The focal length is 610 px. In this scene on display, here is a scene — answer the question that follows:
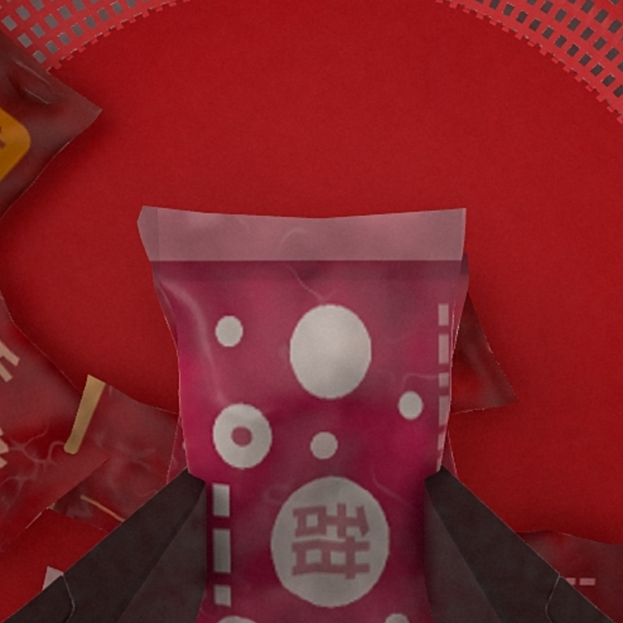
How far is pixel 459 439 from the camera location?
0.540ft

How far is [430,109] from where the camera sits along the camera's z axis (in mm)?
177

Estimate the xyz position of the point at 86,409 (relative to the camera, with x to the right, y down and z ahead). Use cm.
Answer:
(-5.7, 2.5, 15.7)

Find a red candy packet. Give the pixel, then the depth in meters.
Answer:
(19, 410), 0.155 meters

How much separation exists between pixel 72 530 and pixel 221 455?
87 millimetres

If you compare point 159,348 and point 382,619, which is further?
point 159,348

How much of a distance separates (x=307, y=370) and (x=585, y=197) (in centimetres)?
11.6

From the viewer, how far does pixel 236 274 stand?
10.1 cm

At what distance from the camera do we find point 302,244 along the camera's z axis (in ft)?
0.334

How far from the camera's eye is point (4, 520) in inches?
6.11

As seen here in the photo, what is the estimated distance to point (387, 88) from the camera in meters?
0.178

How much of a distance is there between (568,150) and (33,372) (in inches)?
6.30

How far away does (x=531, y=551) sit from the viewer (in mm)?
82

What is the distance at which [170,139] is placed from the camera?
0.584 feet

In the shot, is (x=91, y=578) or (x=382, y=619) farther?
(x=382, y=619)

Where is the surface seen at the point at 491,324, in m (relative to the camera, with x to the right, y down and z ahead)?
(0.050, 0.004, 0.168)

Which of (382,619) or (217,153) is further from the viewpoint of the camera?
(217,153)

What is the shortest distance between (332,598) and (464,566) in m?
0.032
